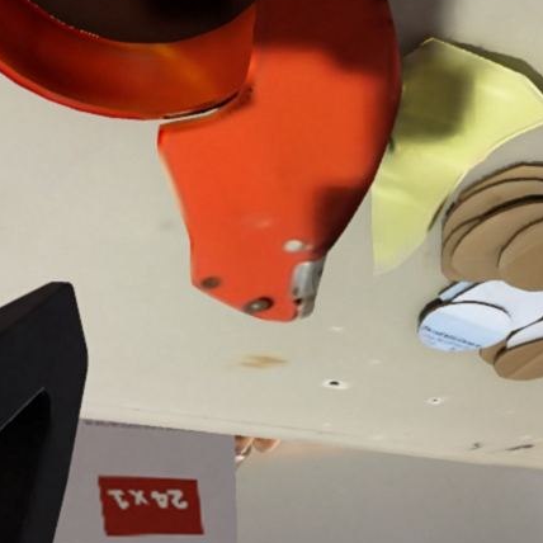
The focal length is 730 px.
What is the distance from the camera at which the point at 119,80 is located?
0.176 metres

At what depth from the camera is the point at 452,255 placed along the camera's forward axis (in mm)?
300

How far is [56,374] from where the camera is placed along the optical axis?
9.0 cm

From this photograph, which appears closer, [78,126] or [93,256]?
[78,126]

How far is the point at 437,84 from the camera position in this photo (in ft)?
0.764

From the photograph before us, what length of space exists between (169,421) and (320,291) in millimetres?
151

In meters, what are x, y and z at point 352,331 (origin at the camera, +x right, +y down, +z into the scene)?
(0.041, 0.030, 0.366)

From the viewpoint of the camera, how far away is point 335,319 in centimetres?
35.4

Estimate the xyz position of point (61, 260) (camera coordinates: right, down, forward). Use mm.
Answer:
(-84, -4, 295)

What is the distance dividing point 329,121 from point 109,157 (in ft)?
0.353

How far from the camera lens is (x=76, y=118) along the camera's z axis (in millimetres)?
235

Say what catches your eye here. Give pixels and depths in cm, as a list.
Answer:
- yellow paper scrap (442, 85): 23.3 cm

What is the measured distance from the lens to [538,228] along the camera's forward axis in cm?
28.6

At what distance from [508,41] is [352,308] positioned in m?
0.156

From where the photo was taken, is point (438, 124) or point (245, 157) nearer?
point (245, 157)

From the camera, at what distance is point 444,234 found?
29.6cm

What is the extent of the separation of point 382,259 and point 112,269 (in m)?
0.114

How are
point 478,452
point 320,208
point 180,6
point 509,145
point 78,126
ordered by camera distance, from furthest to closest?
point 478,452
point 509,145
point 78,126
point 320,208
point 180,6
